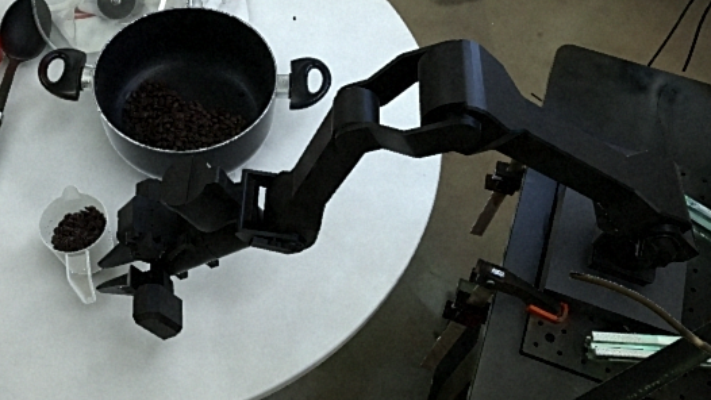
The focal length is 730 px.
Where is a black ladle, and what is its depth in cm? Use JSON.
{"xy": [22, 23], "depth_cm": 111.3}
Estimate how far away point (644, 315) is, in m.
0.761
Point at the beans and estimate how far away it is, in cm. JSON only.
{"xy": [162, 116], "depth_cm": 103.8}
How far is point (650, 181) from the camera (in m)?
0.661
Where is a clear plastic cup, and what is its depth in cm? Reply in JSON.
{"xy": [83, 264], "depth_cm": 85.2}
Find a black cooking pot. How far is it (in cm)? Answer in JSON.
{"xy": [158, 46], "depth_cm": 107.2}
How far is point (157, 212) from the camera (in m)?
0.779
